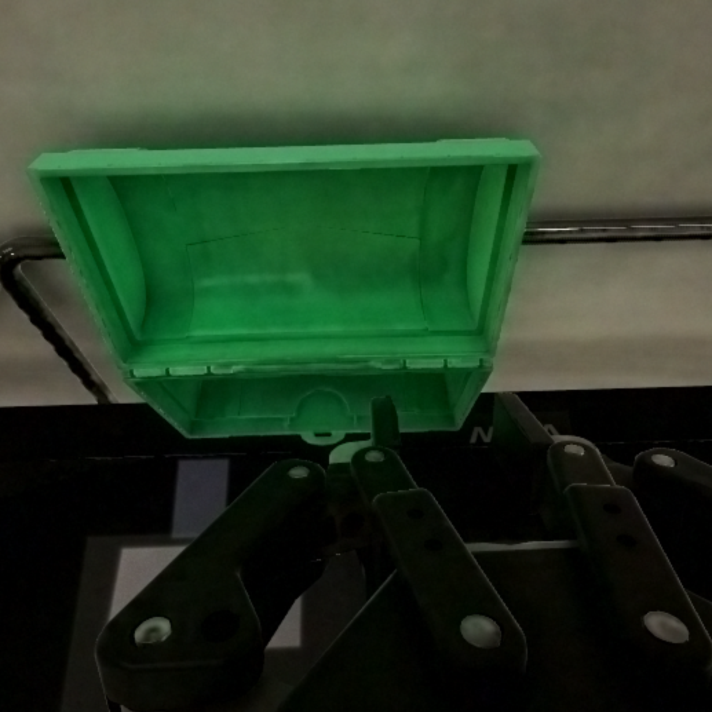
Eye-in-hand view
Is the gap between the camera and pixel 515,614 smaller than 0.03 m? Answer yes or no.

No.

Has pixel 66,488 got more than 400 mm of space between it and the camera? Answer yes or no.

No.

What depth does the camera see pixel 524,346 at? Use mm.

Around 311 mm.

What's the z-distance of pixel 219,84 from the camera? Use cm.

14.6 cm or so.

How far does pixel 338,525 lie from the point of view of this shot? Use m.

Pixel 338,525 sits about 0.119 m away.

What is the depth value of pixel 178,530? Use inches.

Looks like 10.0 in.

